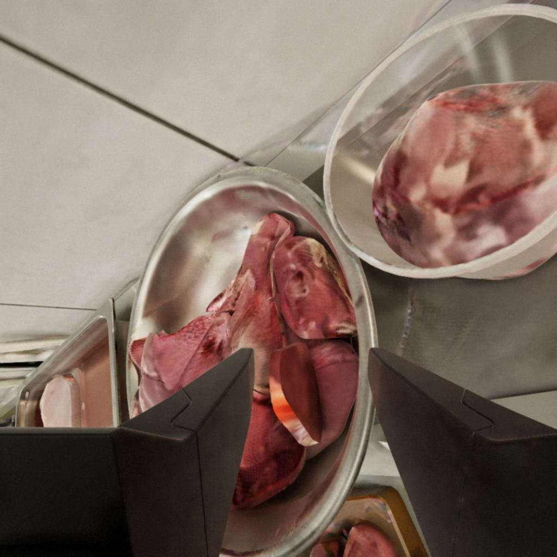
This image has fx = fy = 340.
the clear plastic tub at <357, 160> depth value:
250 millimeters
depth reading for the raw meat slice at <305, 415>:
279 millimeters
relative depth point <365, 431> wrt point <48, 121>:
-72 millimeters
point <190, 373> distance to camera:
309 millimeters
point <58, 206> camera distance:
358 millimeters
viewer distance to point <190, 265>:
431 millimeters
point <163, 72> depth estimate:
254 millimeters
